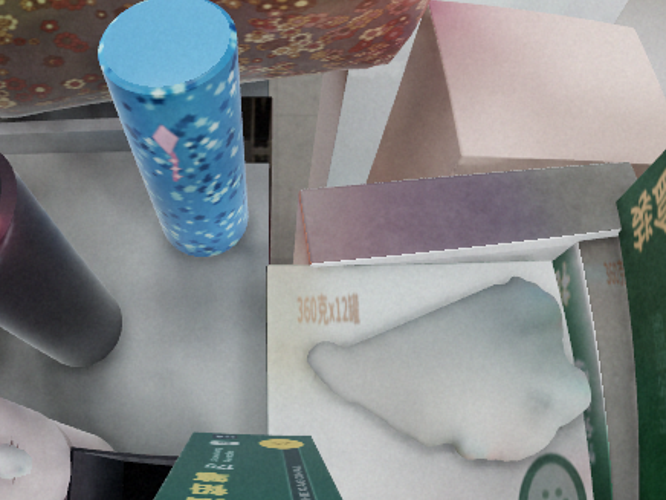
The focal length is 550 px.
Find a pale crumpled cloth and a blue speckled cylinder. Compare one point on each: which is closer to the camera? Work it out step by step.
Pale crumpled cloth: pixel (426, 387), depth ≈ 28.0 cm
Blue speckled cylinder: pixel (185, 129), depth ≈ 24.9 cm
Compare the depths: 24.9 < 28.0
Answer: blue speckled cylinder
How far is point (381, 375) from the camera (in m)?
0.29
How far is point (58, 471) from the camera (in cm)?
21.3
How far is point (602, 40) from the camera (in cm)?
45.2
